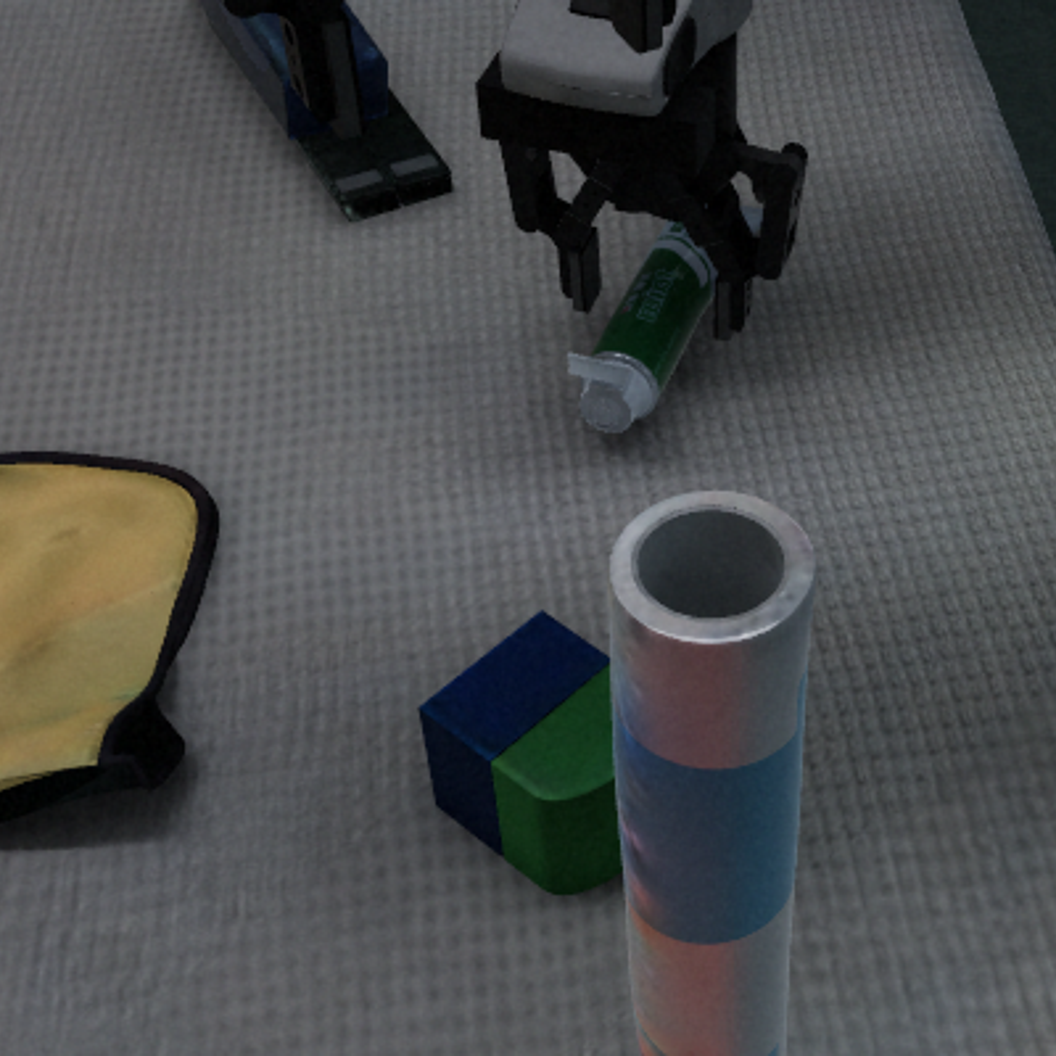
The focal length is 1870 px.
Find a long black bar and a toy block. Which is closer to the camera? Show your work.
Long black bar: pixel (357, 162), depth ≈ 99.3 cm
Toy block: pixel (518, 700), depth ≈ 68.6 cm
Depths: 68.6 < 99.3
Answer: toy block
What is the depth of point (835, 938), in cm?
69.0
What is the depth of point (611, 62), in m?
0.700
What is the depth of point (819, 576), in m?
0.815
